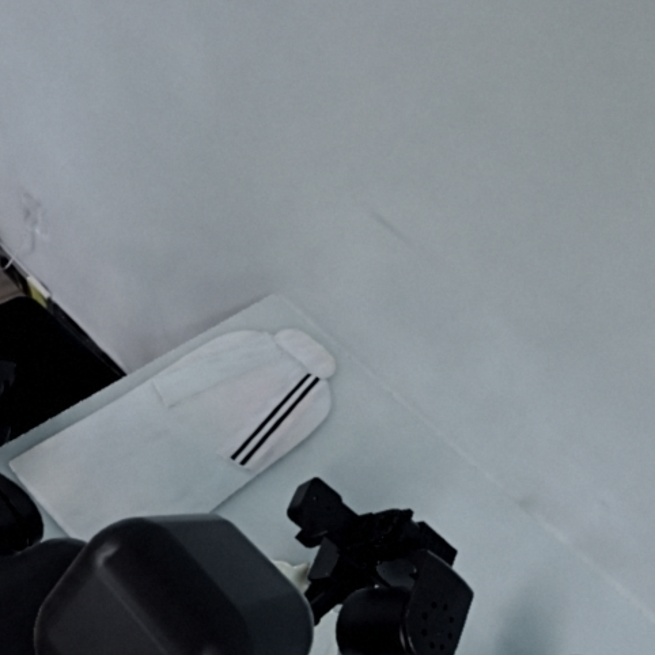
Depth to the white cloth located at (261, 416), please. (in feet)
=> 4.3
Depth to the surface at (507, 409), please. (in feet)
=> 4.1
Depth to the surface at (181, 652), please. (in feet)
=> 1.6
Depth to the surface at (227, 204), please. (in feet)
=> 5.0
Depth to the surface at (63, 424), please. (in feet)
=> 4.1
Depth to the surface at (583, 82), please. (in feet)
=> 2.9
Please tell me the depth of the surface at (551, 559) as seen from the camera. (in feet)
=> 4.1
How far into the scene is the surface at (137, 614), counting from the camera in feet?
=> 1.7
